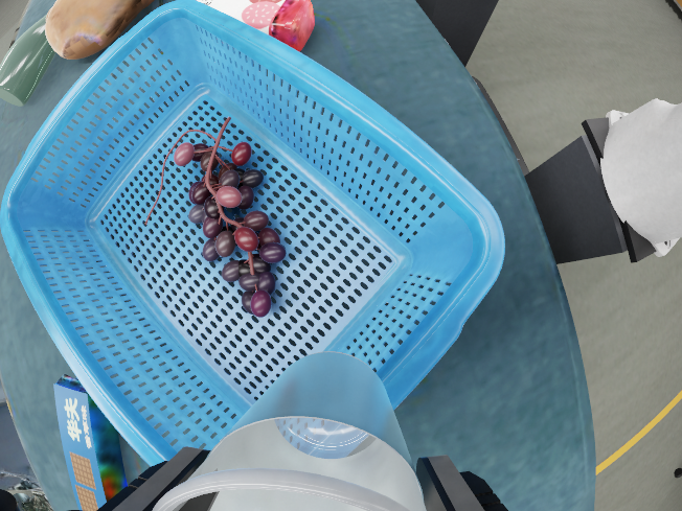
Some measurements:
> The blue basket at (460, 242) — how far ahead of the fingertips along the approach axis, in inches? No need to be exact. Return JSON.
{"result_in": 5}
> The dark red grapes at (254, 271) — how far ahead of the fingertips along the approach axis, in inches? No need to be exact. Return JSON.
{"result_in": 7}
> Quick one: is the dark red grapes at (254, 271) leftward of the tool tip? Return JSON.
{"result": true}
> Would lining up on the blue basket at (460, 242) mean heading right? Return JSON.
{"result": true}
